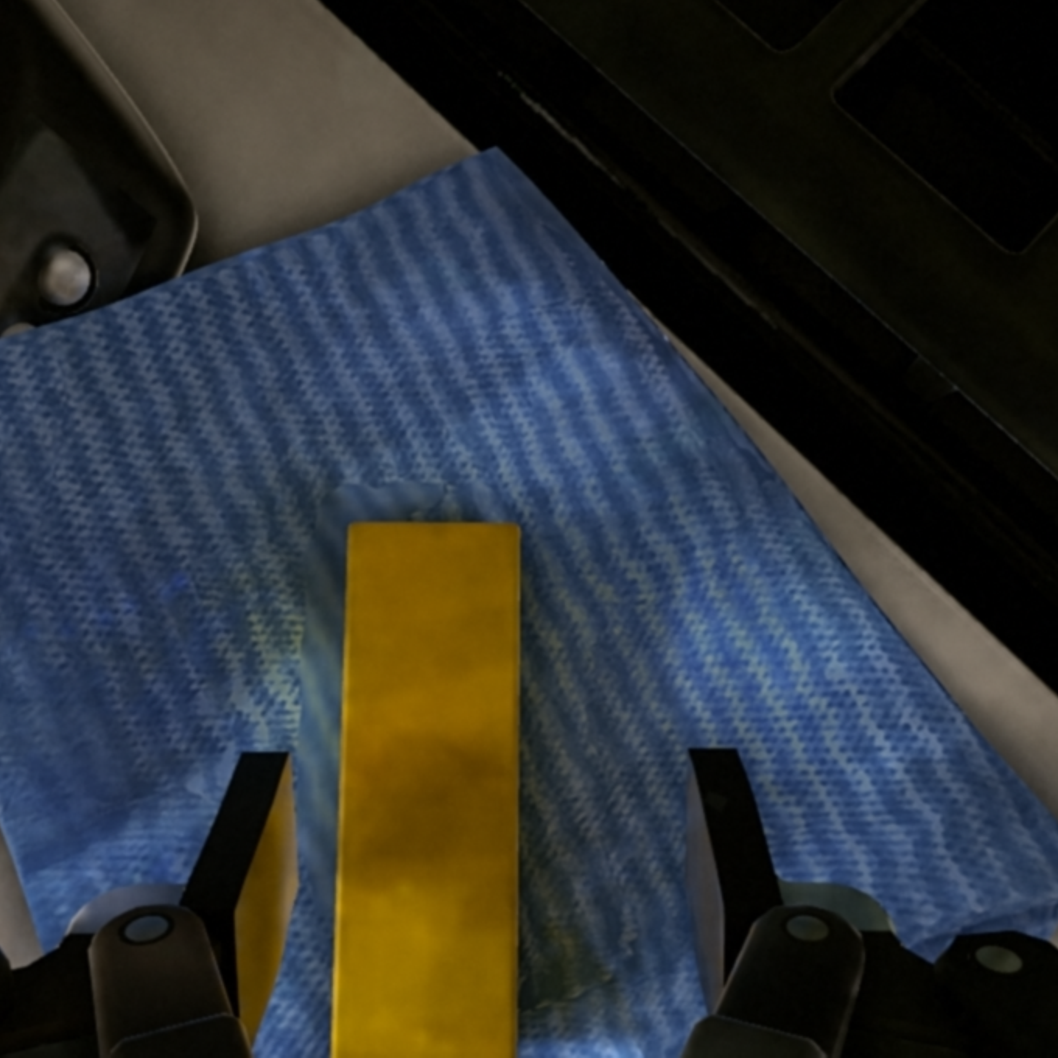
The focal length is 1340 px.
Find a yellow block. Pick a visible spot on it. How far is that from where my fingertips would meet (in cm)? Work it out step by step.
Where the fingertips would meet: at (493, 808), depth ≈ 19.0 cm
Yellow block: at (406, 910), depth ≈ 19.6 cm
Forward = object depth − fingertip depth = 19.6 − 19.0 = 0.6 cm
Right of the fingertips ≈ -1.3 cm
Down from the fingertips ≈ 1.7 cm
Distance = √(forward² + right² + down²) = √(0.6² + (-1.3)² + 1.7²) = 2.2 cm
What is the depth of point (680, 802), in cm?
22.7
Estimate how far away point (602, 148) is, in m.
0.257
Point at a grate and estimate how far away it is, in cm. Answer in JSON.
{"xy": [766, 100], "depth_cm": 21.5}
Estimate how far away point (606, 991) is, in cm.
21.3
